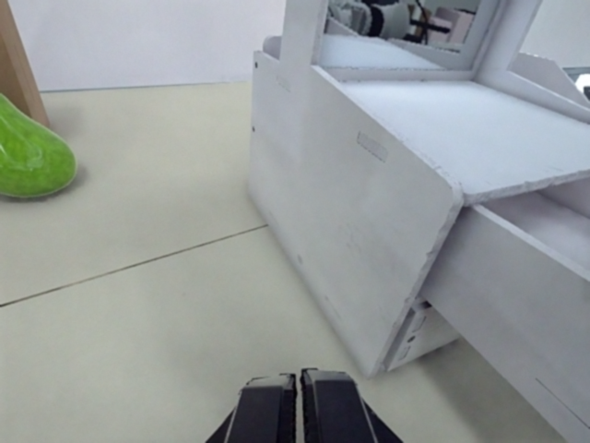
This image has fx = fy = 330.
- the surface at 255,130 offset above or below gripper aim (wrist camera) (centimeters; use signs: + is down): -11
- the surface at 10,230 offset above or below gripper aim (wrist camera) (centimeters; count down as positive): -3
- the surface at 41,404 offset above or below gripper aim (wrist camera) (centimeters; count down as positive): +5
- the surface at 41,404 horizontal side vs hand: left
- the surface at 10,230 lateral offset from jaws (centimeters; count right as positive): -20
